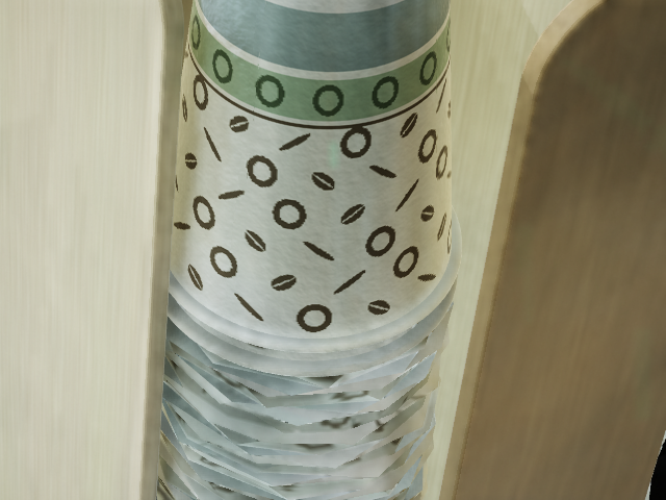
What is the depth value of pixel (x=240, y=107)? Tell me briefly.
Pixel (x=240, y=107) sits about 56.2 cm away.

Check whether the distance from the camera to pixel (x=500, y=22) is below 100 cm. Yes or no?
Yes.

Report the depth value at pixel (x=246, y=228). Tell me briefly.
Close to 58.3 cm.

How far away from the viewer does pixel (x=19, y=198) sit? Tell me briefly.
Estimated at 65.7 cm.

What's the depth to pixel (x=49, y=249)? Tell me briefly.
That's 65.3 cm.

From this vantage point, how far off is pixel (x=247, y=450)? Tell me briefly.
It's about 63.5 cm away.

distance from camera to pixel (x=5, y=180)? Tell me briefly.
Pixel (x=5, y=180) sits about 66.0 cm away.

